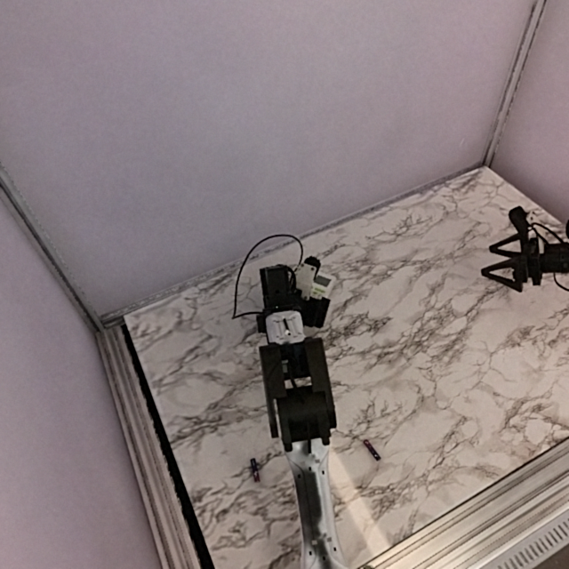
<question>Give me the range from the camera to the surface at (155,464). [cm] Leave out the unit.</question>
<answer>94.5</answer>
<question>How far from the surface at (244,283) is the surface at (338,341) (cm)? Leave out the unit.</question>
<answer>28.4</answer>
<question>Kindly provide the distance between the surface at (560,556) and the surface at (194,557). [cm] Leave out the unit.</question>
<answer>61.3</answer>
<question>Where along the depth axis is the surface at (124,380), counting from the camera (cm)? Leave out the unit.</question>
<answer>107.0</answer>
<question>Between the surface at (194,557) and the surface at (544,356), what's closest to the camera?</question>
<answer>surface at (194,557)</answer>
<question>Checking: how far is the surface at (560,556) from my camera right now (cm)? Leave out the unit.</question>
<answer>77.0</answer>
